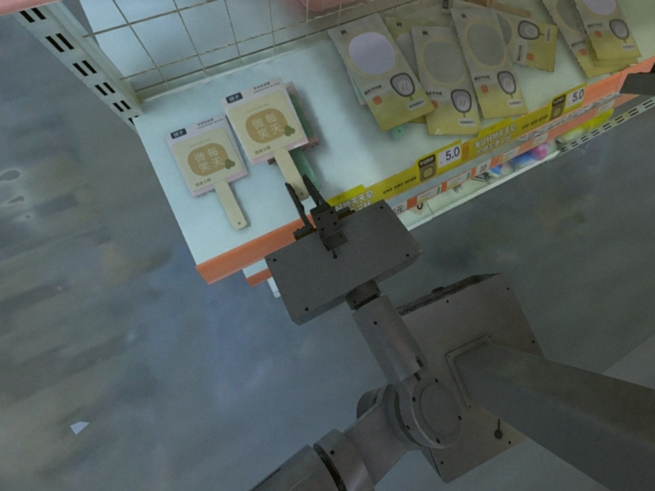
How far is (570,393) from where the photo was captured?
51.4 cm

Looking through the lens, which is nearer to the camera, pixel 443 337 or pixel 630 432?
pixel 630 432

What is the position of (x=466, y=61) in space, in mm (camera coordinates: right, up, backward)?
(261, 344, -467)

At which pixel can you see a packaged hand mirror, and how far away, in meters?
(605, 34), 0.506 meters

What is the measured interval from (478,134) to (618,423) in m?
0.545

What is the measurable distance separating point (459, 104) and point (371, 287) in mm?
405

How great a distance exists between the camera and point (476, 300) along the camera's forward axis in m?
0.905

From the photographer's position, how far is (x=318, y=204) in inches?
13.51

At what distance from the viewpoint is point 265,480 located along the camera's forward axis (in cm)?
20.0

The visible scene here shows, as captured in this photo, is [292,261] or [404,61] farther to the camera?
[404,61]

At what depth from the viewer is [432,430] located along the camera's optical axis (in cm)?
21.8

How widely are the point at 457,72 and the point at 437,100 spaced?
7.6 cm

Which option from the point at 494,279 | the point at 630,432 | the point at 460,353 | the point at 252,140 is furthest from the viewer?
the point at 494,279

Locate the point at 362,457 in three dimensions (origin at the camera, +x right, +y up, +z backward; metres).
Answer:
(0.032, -0.194, -0.228)

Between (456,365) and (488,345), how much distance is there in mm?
125

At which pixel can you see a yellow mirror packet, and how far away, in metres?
(528, 47), 0.501 metres

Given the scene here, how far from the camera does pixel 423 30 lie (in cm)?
47.8

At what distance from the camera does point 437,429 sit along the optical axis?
21.8cm

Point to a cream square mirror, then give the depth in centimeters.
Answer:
(274, 120), 37.3 centimeters

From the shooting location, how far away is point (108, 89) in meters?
0.347
